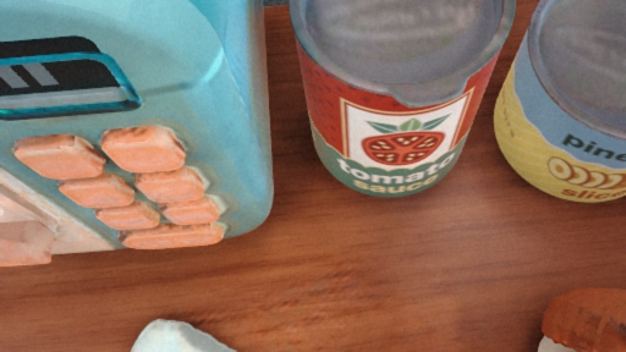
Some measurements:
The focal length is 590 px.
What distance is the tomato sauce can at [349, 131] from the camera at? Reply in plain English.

The tomato sauce can at [349, 131] sits 0.186 m from the camera.

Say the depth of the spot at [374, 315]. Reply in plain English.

From the lens, the spot at [374, 315] is about 0.216 m away.

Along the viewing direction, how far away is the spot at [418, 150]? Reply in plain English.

Relative to the camera, the spot at [418, 150] sits at a depth of 0.191 m.

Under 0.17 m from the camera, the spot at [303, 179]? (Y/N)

N

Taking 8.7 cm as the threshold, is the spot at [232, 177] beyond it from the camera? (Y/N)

Y

